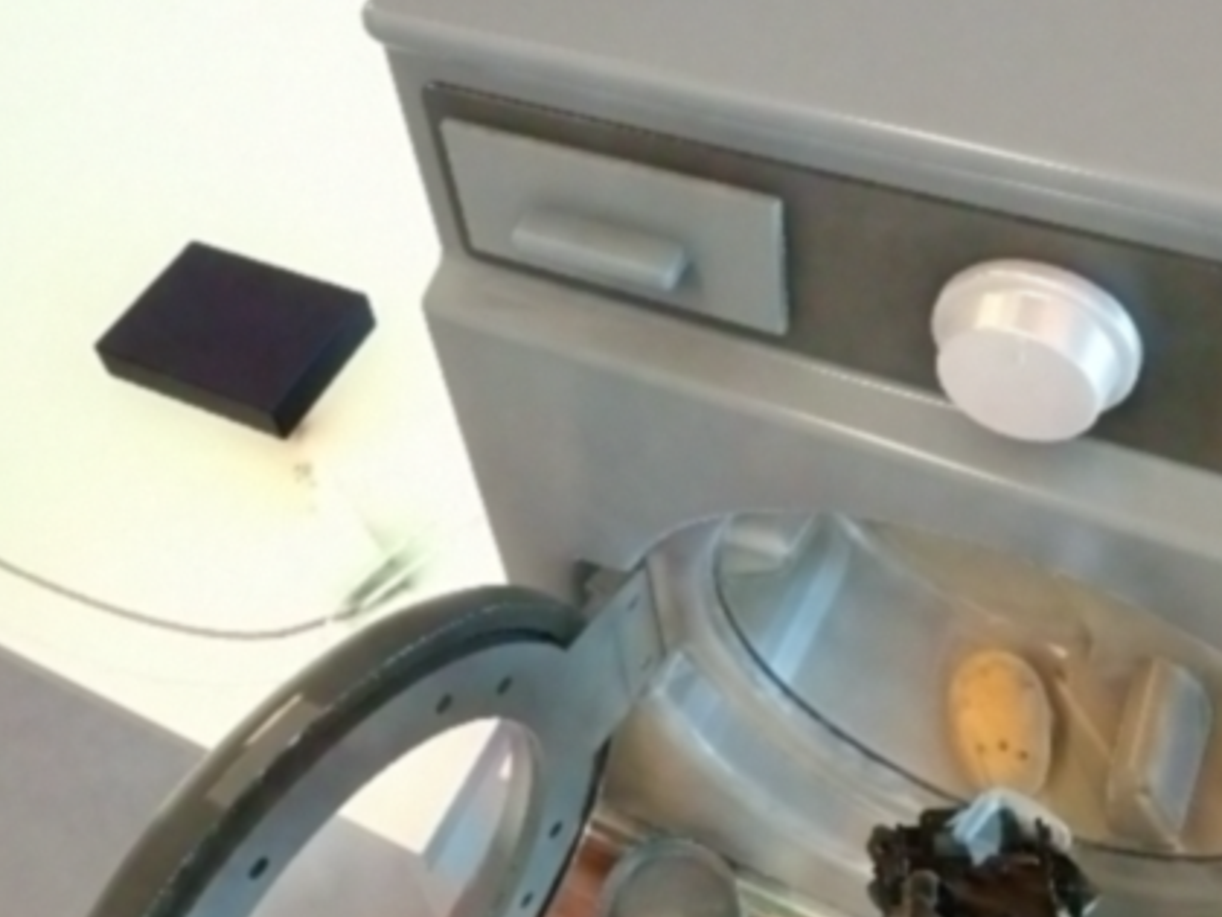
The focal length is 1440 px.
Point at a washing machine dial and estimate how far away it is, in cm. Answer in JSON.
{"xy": [1028, 347], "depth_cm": 33.5}
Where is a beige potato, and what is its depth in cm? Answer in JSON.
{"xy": [1008, 755], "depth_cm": 58.8}
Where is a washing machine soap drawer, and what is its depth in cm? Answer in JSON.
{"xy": [603, 222], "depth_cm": 40.0}
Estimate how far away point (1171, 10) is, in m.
0.351
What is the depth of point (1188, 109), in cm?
32.6
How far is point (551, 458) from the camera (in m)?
0.484
